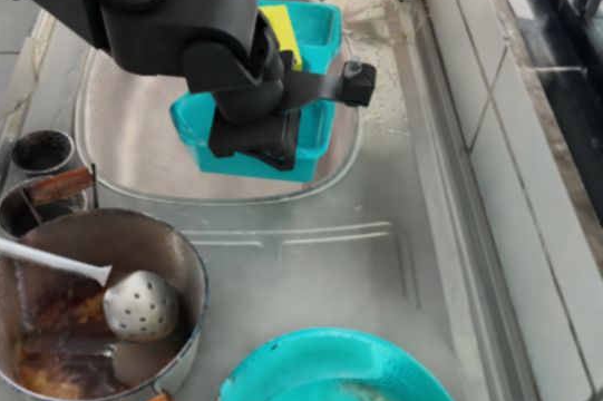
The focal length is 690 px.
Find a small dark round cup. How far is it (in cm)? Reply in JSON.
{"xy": [38, 147], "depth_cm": 75.7}
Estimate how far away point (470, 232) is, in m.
0.677
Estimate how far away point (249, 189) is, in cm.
88.0
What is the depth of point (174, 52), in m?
0.510
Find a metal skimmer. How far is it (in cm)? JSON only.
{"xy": [135, 297], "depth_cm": 59.7}
